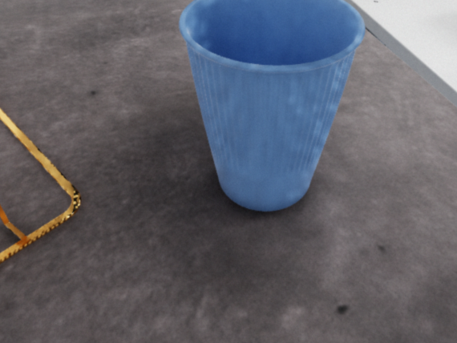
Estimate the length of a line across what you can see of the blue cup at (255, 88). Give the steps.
True size ≈ 7.1 cm
Endpoints: (190, 65), (334, 117)
Apparent size = √((334 − 190)² + (117 − 65)²) = 153 px
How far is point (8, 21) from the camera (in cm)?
40.4
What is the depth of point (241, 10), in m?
0.218
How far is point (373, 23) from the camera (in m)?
0.431
